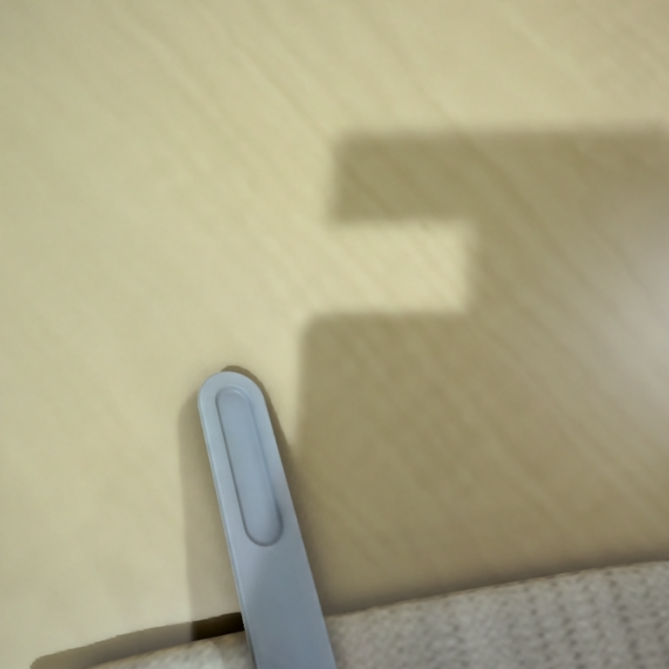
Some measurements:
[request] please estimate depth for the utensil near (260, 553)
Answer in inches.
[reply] 6 inches
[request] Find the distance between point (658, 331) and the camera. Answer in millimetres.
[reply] 173 millimetres
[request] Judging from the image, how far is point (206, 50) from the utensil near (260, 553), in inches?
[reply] 6 inches
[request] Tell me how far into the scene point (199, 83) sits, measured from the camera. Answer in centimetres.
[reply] 20 centimetres
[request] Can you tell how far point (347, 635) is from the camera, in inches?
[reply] 6 inches
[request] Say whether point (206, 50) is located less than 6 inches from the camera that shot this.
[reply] no
